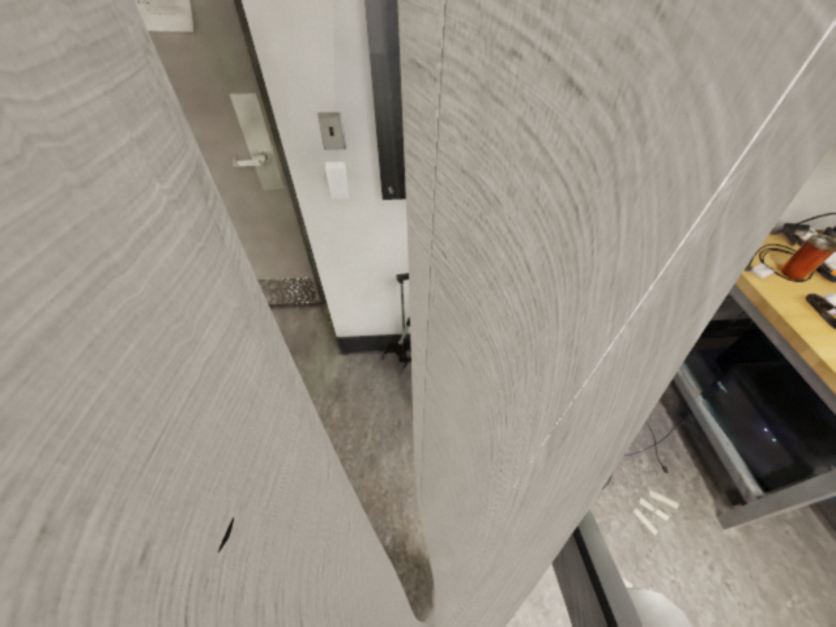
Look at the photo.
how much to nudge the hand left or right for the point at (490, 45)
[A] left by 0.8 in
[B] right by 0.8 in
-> [B]
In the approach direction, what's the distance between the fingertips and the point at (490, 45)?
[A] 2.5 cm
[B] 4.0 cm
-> [A]
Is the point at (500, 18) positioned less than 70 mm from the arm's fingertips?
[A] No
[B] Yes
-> [A]
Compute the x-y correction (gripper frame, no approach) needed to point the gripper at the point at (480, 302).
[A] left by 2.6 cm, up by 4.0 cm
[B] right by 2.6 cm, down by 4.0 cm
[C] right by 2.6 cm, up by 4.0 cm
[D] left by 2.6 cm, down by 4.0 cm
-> [C]
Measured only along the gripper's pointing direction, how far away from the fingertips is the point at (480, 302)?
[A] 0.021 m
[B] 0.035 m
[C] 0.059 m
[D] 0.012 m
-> [B]
